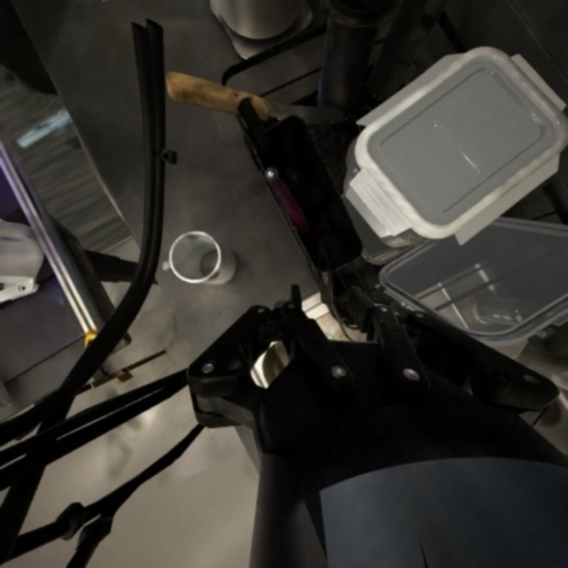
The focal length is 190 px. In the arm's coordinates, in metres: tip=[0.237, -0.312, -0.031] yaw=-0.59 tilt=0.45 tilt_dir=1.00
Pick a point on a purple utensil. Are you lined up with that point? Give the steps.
Purple utensil: at (286, 198)
Going straight down, the gripper lands at: (320, 294)
Gap right in the picture: about -0.035 m
Gap up in the picture: about 0.090 m
Picture right, in the arm's axes = (cos(yaw), sin(yaw)) = (cos(-0.59), sin(-0.59)) = (0.831, -0.556)
Picture up, in the arm's axes = (-sin(yaw), cos(yaw)) = (0.556, 0.831)
Move = gap right * picture right + gap up * picture up = -0.035 * (0.831, -0.556) + 0.090 * (0.556, 0.831) = (0.021, 0.094) m
New position = tip + move = (0.237, -0.312) + (0.021, 0.094) = (0.258, -0.218) m
Length of the move = sqrt(0.021^2 + 0.094^2) = 0.096 m
Lined up (within 0.02 m)? 0.096 >= 0.02, so no
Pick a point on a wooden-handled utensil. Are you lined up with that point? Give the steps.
Wooden-handled utensil: at (224, 98)
Going straight down, the gripper lands at: (320, 294)
Gap right in the picture: about -0.113 m
Gap up in the picture: about 0.224 m
Picture right, in the arm's axes = (cos(yaw), sin(yaw)) = (cos(-0.59), sin(-0.59)) = (0.831, -0.556)
Picture up, in the arm's axes = (-sin(yaw), cos(yaw)) = (0.556, 0.831)
Move = gap right * picture right + gap up * picture up = -0.113 * (0.831, -0.556) + 0.224 * (0.556, 0.831) = (0.031, 0.249) m
New position = tip + move = (0.237, -0.312) + (0.031, 0.249) = (0.268, -0.063) m
Length of the move = sqrt(0.031^2 + 0.249^2) = 0.251 m
Lined up (within 0.02 m)? 0.251 >= 0.02, so no
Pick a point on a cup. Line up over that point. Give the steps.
Cup: at (219, 266)
Going straight down, the gripper lands at: (320, 294)
Gap right in the picture: about -0.127 m
Gap up in the picture: about 0.034 m
Picture right, in the arm's axes = (cos(yaw), sin(yaw)) = (cos(-0.59), sin(-0.59)) = (0.831, -0.556)
Picture up, in the arm's axes = (-sin(yaw), cos(yaw)) = (0.556, 0.831)
Move = gap right * picture right + gap up * picture up = -0.127 * (0.831, -0.556) + 0.034 * (0.556, 0.831) = (-0.087, 0.099) m
New position = tip + move = (0.237, -0.312) + (-0.087, 0.099) = (0.150, -0.213) m
Length of the move = sqrt((-0.087)^2 + 0.099^2) = 0.132 m
Lined up to begin with (within 0.02 m)? 0.132 >= 0.02, so no
